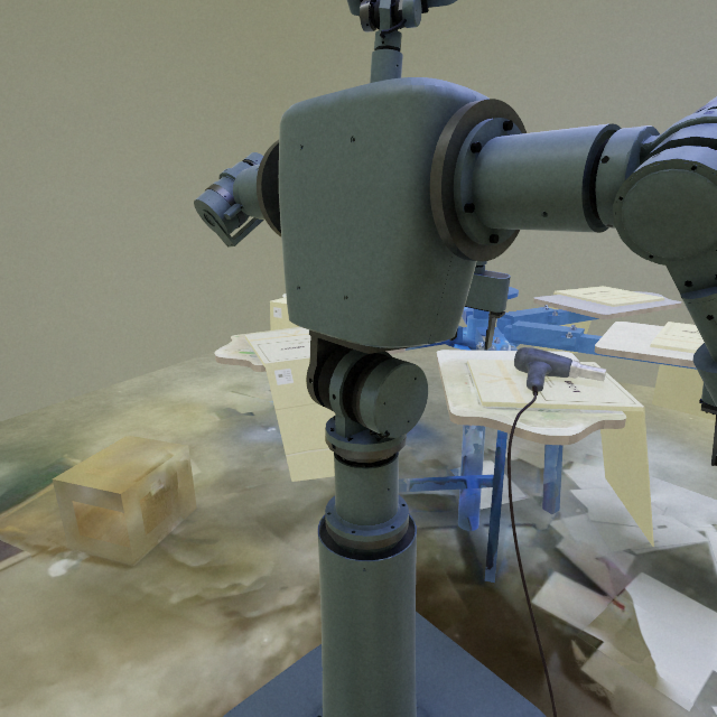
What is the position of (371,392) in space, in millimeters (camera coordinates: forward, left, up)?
(657, -17, -45)

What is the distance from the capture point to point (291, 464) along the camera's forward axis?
4.691ft

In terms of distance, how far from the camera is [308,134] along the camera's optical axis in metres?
0.63

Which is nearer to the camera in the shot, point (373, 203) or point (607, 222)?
point (607, 222)

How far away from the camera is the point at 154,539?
205.9 centimetres

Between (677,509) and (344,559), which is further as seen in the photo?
(677,509)

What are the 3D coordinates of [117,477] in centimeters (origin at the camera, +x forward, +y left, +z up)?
(197.2, 95.3, -47.1)

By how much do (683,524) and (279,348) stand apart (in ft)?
6.27

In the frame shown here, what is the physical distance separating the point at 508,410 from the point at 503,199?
0.67m

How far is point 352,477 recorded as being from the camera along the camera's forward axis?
738mm

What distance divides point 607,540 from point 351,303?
1.96 metres

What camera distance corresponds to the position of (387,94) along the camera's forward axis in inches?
20.74

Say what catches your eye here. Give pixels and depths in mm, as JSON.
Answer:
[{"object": "brown cardboard box", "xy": [118, 506], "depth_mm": 1889}, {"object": "gift box", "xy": [634, 461], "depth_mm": 1161}, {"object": "hot air blower", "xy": [541, 360], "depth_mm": 1203}, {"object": "white paper sheet", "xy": [668, 604], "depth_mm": 1735}]

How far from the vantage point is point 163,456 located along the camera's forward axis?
2130mm

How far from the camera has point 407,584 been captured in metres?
0.79

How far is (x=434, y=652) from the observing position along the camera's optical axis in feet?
3.84

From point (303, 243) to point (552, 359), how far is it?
2.536 feet

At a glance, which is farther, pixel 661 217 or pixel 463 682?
pixel 463 682
